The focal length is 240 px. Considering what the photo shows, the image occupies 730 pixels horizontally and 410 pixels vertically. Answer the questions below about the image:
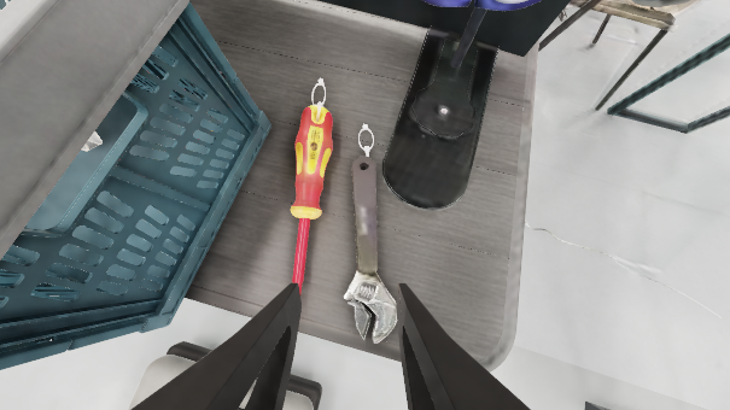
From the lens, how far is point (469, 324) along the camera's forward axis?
198 mm

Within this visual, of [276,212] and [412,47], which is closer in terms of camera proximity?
[276,212]

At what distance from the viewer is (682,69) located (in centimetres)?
83.6

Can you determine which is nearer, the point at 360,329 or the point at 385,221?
the point at 360,329

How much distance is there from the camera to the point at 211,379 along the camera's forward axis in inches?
1.88

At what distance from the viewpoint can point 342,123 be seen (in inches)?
9.36

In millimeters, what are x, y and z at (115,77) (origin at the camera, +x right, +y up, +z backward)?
(-108, 55, -101)

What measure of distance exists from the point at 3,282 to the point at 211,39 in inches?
8.41

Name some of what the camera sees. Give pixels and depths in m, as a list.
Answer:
- adjustable wrench (366, 275): 0.197 m

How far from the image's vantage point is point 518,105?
9.75 inches

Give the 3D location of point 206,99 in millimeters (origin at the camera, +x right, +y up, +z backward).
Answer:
(-107, 72, -160)

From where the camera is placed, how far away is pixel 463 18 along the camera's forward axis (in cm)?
24.5

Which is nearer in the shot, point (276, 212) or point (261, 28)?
point (276, 212)

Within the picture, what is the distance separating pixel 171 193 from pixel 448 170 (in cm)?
21.6

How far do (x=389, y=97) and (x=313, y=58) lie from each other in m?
0.094

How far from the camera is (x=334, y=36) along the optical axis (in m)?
0.263

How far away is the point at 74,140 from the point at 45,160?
11 mm

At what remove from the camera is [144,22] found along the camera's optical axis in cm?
10.4
